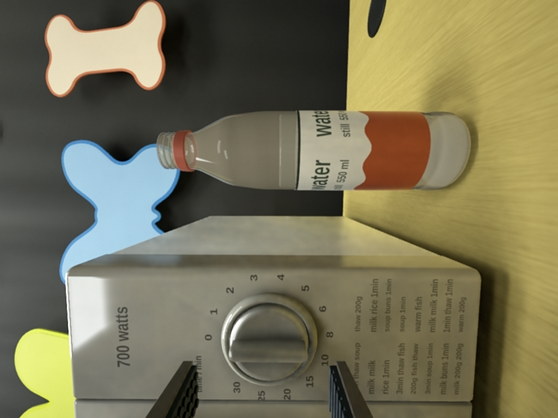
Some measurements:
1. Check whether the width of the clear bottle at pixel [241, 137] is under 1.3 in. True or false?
false
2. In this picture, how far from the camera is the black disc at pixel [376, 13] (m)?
around 0.319 m
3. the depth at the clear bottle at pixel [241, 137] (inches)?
around 6.3 in
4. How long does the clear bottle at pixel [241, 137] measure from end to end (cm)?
around 21.3 cm
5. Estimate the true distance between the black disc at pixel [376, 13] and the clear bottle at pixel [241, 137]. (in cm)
around 30.6 cm
